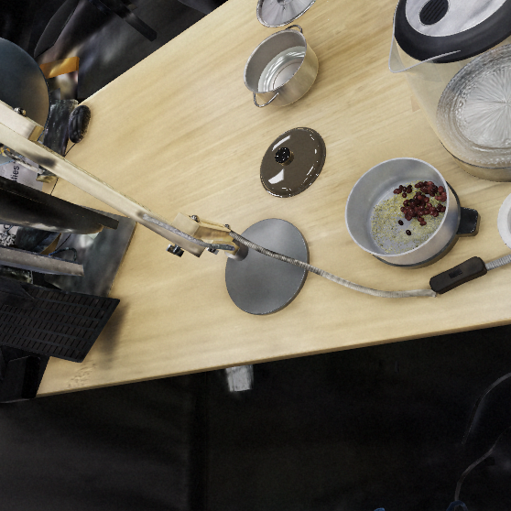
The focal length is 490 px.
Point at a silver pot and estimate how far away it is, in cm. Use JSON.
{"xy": [273, 75], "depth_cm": 86.4}
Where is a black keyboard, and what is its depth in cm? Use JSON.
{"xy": [47, 323], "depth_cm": 98.0}
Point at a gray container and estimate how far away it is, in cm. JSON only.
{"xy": [399, 169], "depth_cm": 60.9}
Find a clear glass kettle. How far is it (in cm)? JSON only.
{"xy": [494, 85], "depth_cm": 41.7}
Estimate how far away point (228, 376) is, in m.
1.683
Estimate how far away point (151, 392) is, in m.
1.552
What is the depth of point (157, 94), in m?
1.095
